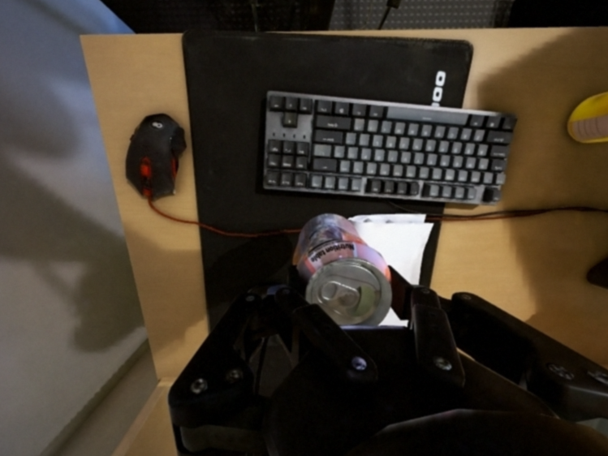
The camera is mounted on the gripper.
1. Which lies at the greater depth: the black computer mouse @ (154, 169) or the surface at (262, 18)?
A) the surface at (262, 18)
B) the black computer mouse @ (154, 169)
A) the surface at (262, 18)
2. Based on this photo, what's the distance between the black computer mouse @ (154, 169) and the surface at (193, 332)?
A) 12in
B) 91in
C) 23in
D) 46in
A) 12in
3. Camera distance of the surface at (133, 6)?
A) 36in
B) 62in
A) 36in
